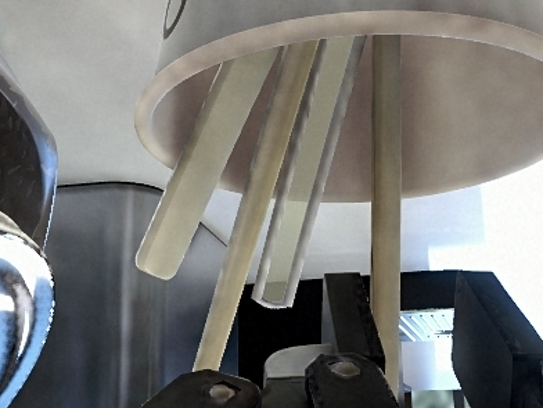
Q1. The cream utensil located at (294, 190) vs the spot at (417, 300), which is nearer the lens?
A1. the cream utensil located at (294, 190)

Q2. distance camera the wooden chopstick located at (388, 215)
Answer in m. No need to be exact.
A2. 0.21 m

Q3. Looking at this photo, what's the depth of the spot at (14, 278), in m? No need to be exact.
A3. 0.28 m

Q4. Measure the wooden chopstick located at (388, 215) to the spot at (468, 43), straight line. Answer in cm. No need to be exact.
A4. 5 cm

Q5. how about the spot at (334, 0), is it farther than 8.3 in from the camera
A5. no

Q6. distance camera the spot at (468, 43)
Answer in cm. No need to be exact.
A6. 20 cm

